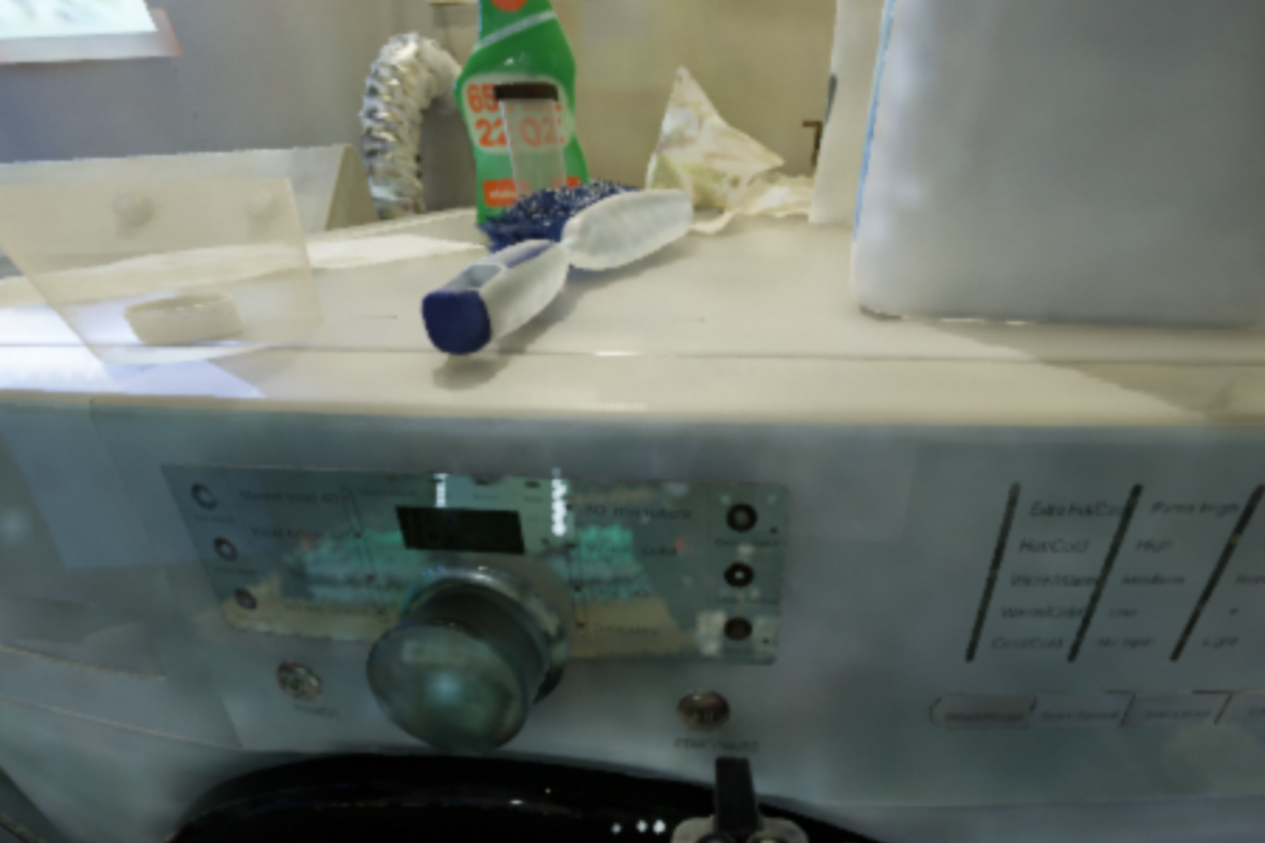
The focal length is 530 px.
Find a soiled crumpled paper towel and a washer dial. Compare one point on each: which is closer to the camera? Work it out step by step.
Soiled crumpled paper towel: pixel (717, 170), depth ≈ 53.0 cm
Washer dial: pixel (474, 647), depth ≈ 15.0 cm
Compare the depths: 15.0 < 53.0
Closer: washer dial
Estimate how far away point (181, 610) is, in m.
0.196
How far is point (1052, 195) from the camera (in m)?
0.182
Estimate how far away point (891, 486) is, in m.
0.148
